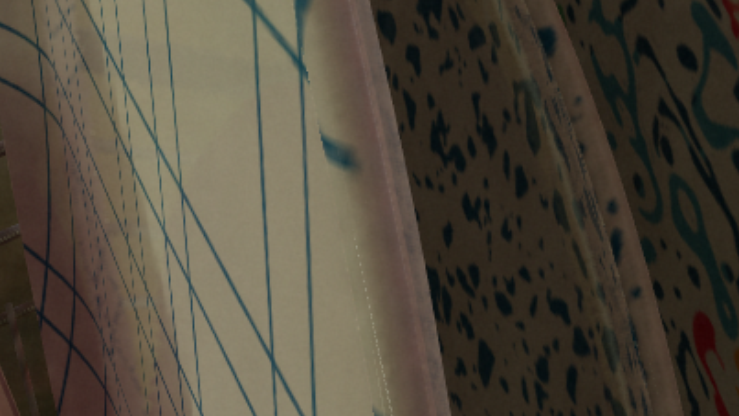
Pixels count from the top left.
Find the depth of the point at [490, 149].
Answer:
Approximately 18 centimetres.
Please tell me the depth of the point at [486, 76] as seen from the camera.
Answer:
The point at [486, 76] sits about 18 centimetres away.
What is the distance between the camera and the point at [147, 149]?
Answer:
Looks like 18 centimetres.
